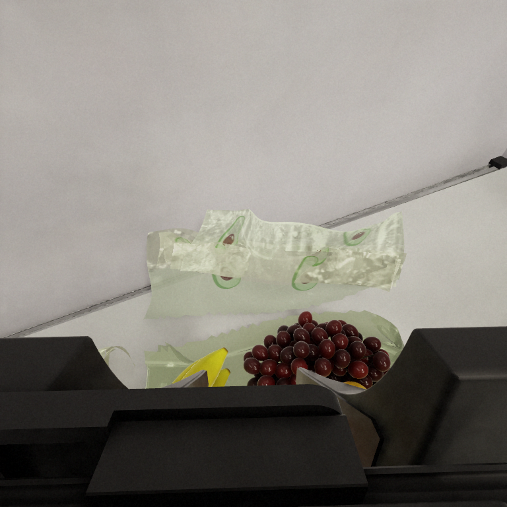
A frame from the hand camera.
Say how the jaws should travel, in their own frame, to arrive at pixel 158,193. Measure in cm.
11.5 cm left / 2.8 cm up / 25.5 cm forward
Checking alignment with pixel 39,121: does the arm go left or right?
Left
If I want the jaws centered on pixel 39,121 vertically in the wrist view, how far up or down do I go? Measure in cm.
11.5 cm up
Tell me the end-effector-frame translation to pixel 305,16. Measure in cm.
6.1 cm right / 20.9 cm up / 26.4 cm forward
Give the depth of pixel 39,121 relative to the camera. Measure in cm.
26.1 cm
How far must I translate sideways so my jaws align with the pale green plastic bag at 325,272? Measure in cm.
10.3 cm right
Approach-axis distance from fingertips to the pale green plastic bag at 325,272, please. Measure in cm.
22.5 cm
